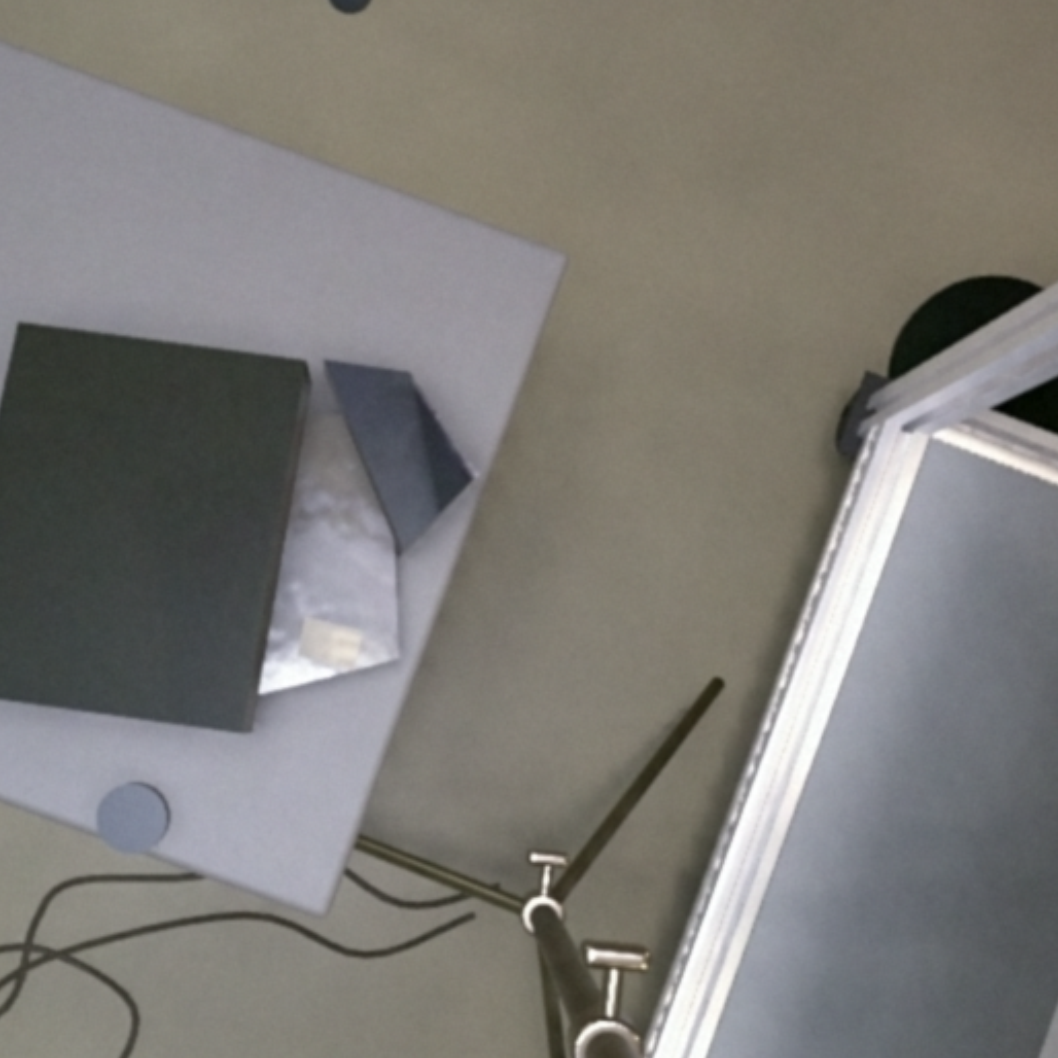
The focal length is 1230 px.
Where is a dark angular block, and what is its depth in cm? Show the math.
Position in the image: (408, 468)
Edge pixels: (360, 459), (444, 424)
Size in pixels = √((444 - 360)² + (459 - 424)²) = 91 px
Actual size ≈ 5.6 cm
Distance from the camera = focal length · actual size / size in pixels = 1230 · 5.6 / 91 = 75.7 cm
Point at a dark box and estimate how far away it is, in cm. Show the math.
Position in the image: (114, 476)
Edge pixels: (94, 711), (158, 339)
Size in pixels = √((158 - 94)² + (711 - 339)²) = 377 px
Actual size ≈ 22.6 cm
Distance from the camera = focal length · actual size / size in pixels = 1230 · 22.6 / 377 = 73.7 cm
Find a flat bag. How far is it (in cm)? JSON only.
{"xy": [355, 575], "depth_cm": 78.0}
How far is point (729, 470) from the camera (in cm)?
116.1
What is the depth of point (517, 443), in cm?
115.6
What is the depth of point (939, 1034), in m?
1.000
